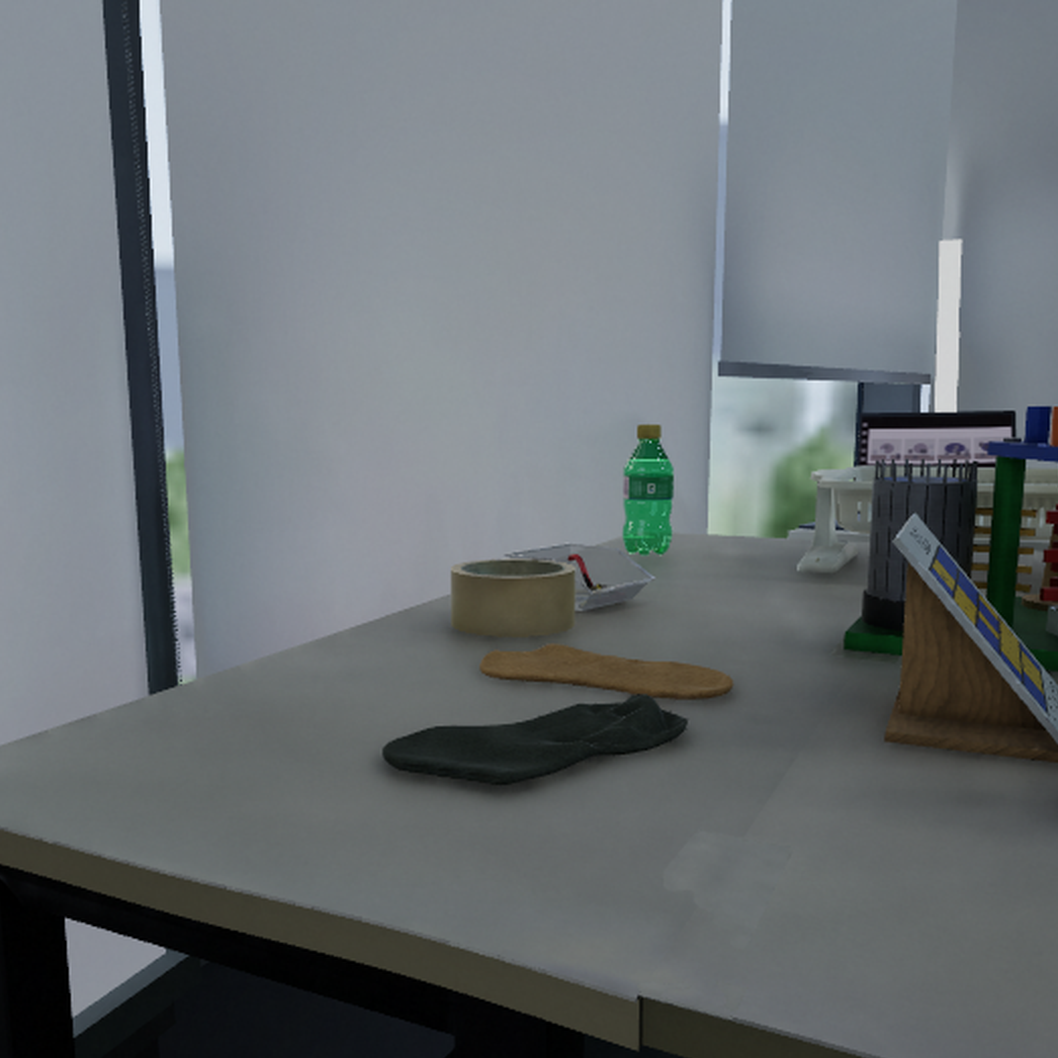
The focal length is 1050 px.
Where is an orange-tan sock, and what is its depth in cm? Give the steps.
Location: (670, 680)
Endpoints: (485, 656), (732, 685)
Size in the image = sqrt((732 - 485)^2 + (685 - 656)^2) = 249 px
Real size: about 17.7 cm
Distance = focal length * real size / size in the image = 1050 * 17.7 / 249 = 74.6 cm
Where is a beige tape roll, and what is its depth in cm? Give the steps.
Location: (533, 605)
Endpoints: (451, 597), (574, 597)
Size in the image = 574 - 451 = 123 px
Real size: about 10.2 cm
Distance = focal length * real size / size in the image = 1050 * 10.2 / 123 = 87.1 cm
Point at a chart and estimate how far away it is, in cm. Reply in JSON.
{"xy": [949, 632], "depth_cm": 59.3}
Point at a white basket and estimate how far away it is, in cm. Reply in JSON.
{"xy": [832, 484], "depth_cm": 110.1}
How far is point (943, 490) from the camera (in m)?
0.775
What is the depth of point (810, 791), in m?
0.509
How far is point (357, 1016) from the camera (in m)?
1.375
